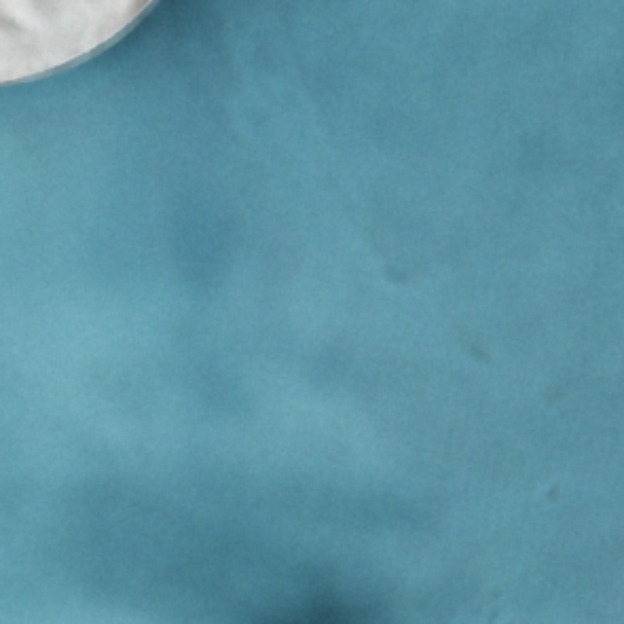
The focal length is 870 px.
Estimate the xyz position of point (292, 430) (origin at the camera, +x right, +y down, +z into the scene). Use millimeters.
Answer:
(-3, 20, 154)

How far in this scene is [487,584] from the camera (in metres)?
0.177

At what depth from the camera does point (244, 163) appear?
13.6cm

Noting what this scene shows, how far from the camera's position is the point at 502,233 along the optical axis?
0.496 feet

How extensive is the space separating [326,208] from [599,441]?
0.075 m

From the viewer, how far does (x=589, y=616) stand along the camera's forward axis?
0.187 meters

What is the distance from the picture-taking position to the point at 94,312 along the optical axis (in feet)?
0.453

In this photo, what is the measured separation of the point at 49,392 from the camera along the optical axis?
141 mm

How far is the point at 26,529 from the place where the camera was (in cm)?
14.8

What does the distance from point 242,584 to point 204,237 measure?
0.065 m

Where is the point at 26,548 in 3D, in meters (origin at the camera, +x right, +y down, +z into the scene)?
(-0.046, 0.038, 0.149)

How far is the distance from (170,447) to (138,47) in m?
0.065

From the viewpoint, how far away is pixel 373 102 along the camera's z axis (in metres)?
0.137

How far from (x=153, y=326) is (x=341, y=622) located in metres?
0.071

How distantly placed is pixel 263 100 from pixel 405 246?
35 millimetres

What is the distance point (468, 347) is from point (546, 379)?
0.018m

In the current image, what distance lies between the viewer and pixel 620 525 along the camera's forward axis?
18.1 cm

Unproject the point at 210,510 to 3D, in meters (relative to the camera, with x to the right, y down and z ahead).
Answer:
(-0.017, 0.034, 0.155)
